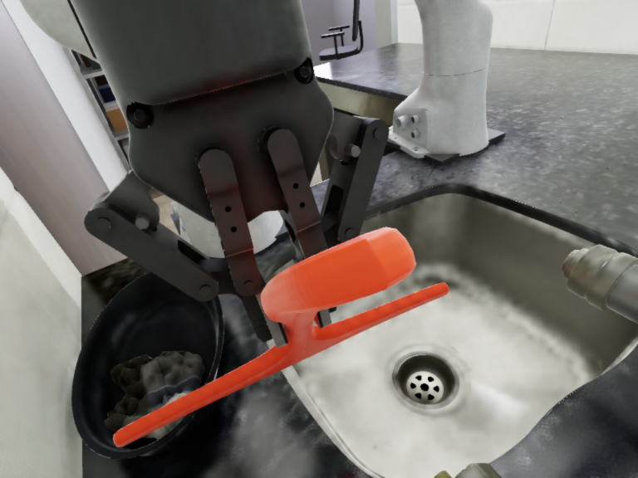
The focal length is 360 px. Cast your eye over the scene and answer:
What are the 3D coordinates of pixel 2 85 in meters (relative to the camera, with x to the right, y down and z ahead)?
(-0.558, -0.272, 0.630)

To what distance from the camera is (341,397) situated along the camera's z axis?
54.6cm

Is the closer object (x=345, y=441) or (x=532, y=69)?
(x=345, y=441)

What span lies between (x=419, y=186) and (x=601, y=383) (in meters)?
0.382

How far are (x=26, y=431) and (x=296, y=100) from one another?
31.4 centimetres

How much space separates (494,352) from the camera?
57.0 cm

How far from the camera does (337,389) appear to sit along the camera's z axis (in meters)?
0.557

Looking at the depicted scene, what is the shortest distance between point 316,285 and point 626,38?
55.76 inches

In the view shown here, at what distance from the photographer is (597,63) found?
3.280 feet

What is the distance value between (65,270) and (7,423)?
29.7 cm

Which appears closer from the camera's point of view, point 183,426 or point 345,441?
point 183,426

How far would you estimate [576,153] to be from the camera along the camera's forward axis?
616 millimetres

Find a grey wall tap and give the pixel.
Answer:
[611, 280]

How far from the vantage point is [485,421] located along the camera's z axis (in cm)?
49.0

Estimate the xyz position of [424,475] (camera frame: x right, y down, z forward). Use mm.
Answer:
(132, 297, 448)

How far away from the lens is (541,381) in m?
0.517

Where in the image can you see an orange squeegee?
(291, 295)

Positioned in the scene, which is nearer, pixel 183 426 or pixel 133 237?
pixel 133 237

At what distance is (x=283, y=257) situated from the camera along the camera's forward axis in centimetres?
52.0
